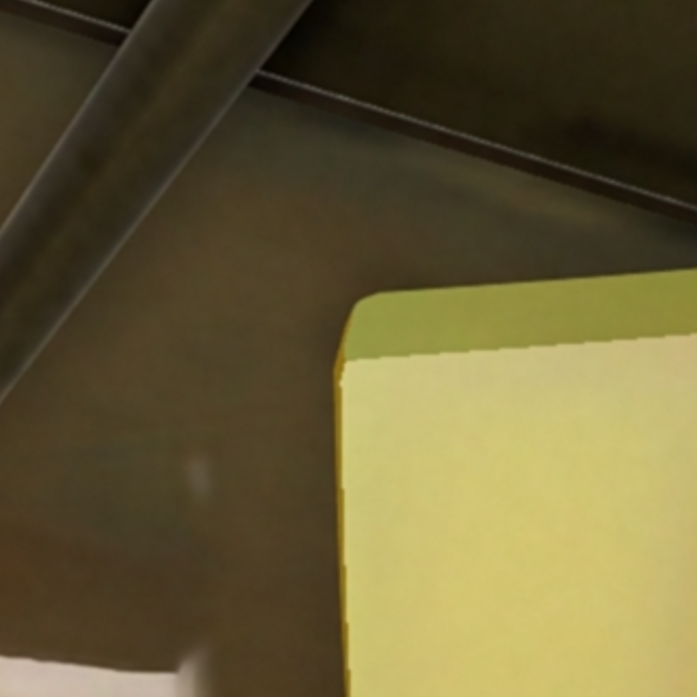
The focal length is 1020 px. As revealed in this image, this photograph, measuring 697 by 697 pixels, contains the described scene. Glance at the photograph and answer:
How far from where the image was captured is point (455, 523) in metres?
0.074

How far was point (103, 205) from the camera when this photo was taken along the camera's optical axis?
0.222ft

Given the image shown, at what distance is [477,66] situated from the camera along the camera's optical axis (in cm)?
7.1

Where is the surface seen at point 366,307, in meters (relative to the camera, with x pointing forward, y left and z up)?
(0.073, -0.001, 0.003)

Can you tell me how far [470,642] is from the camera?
3.14 inches

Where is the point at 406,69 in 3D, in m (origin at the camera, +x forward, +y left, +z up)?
(0.072, -0.004, 0.020)

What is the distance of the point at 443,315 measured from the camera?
71 mm

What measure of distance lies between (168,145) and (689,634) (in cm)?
5.4

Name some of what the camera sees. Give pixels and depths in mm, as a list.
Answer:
- foam strip (481, 434): 70 mm

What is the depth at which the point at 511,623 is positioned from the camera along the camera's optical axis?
79 millimetres

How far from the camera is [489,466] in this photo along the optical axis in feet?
0.235

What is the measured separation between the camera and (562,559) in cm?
7.6
